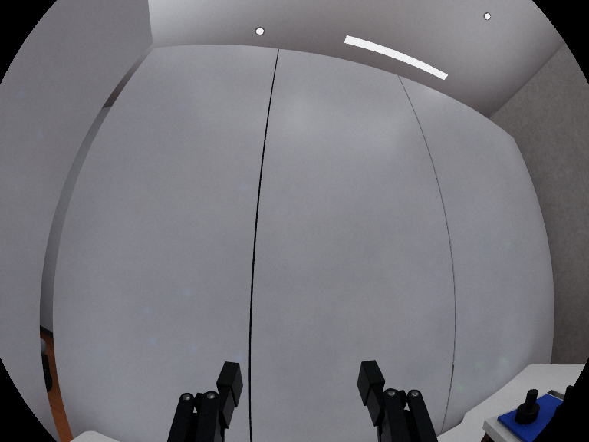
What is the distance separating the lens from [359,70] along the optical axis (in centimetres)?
54.2

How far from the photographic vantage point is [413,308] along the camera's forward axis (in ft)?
1.12

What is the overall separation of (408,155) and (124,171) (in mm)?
598

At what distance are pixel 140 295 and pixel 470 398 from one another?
71.7 centimetres

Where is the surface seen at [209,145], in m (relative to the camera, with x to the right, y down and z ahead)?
(-0.158, -0.140, 0.380)

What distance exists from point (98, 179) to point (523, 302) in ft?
3.71

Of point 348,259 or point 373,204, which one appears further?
point 373,204

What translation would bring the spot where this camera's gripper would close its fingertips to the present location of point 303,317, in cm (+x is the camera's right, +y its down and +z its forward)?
(1.0, 6.6, 22.2)

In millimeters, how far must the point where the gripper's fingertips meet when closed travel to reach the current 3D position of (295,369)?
242

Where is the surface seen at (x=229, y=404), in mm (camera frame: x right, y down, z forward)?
(-28, 79, 71)

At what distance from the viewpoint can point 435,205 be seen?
422 millimetres

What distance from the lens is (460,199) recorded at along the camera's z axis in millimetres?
443

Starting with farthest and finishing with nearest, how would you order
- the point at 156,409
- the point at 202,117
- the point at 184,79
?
the point at 184,79, the point at 202,117, the point at 156,409

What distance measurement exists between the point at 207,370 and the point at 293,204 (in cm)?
30.0

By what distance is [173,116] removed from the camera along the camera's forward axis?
386 mm

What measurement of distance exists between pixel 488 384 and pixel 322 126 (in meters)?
0.76

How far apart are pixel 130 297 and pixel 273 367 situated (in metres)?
0.25

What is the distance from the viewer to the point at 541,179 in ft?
1.87

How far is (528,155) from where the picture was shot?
24.94 inches

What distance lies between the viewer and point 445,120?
541 mm

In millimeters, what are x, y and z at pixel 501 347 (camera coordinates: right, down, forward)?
(542, 330, 335)

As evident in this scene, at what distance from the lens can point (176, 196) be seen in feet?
1.11

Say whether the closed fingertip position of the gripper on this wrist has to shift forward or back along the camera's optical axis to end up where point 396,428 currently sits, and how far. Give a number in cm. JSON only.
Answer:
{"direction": "back", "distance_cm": 4.4}

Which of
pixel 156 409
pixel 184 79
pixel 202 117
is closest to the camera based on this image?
pixel 156 409

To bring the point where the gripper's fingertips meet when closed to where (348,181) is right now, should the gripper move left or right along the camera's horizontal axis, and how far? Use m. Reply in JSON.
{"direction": "right", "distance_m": 0.097}

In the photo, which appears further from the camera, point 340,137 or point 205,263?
point 340,137

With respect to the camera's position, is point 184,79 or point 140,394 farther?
point 184,79
